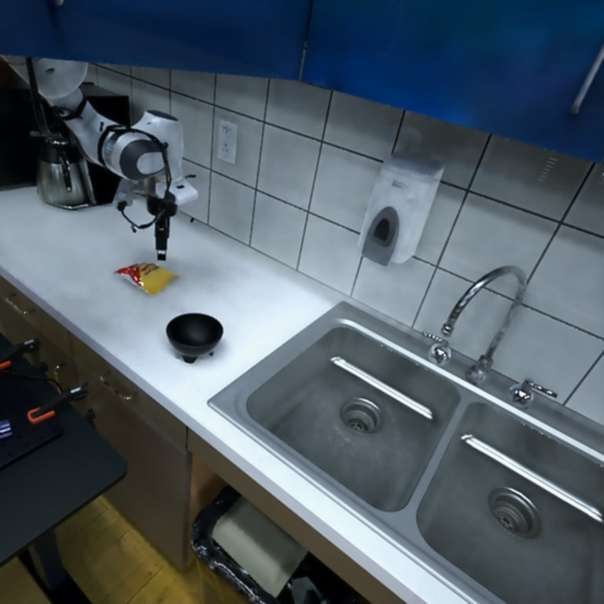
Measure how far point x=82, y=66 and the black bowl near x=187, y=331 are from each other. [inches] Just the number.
21.2
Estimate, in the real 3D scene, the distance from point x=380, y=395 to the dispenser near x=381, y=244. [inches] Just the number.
15.9
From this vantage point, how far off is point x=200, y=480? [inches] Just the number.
41.3
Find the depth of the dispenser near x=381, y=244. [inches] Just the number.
38.9
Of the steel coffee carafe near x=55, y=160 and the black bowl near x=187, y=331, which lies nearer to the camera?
black bowl
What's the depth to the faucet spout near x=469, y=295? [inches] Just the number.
30.4
